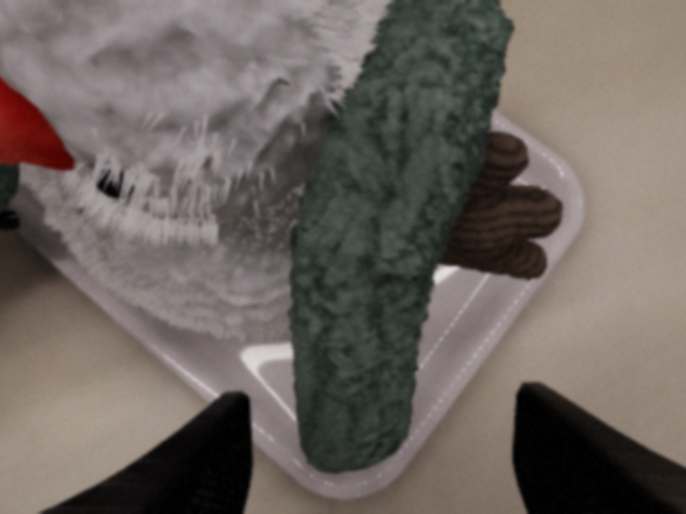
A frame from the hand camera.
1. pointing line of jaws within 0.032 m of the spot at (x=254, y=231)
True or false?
false
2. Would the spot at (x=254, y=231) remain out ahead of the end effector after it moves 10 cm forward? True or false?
false
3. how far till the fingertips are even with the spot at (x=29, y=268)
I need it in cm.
Estimated 13.2 cm.
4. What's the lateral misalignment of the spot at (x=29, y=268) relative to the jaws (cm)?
Best guess: 16.7 cm to the left.
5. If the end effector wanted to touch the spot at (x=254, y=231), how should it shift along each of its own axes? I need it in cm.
Shift 3.7 cm to the left, 3.7 cm up and 4.3 cm forward.
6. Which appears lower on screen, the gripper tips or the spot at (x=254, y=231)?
The gripper tips are lower in the photo.
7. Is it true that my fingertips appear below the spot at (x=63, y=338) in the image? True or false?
True.
